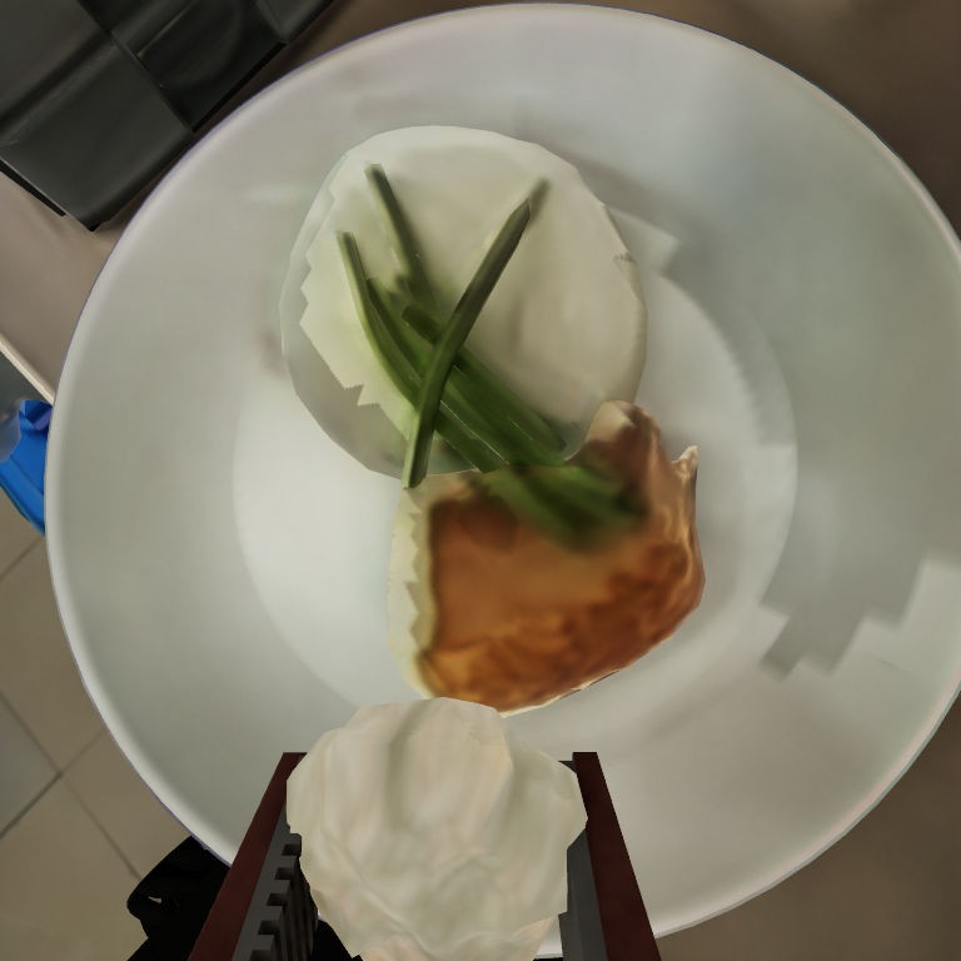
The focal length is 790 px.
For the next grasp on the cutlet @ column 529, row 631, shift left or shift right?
Right
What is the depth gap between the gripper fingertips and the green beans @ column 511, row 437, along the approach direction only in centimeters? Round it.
9 cm
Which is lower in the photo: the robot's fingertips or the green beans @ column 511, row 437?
The robot's fingertips
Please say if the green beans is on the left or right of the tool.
Right
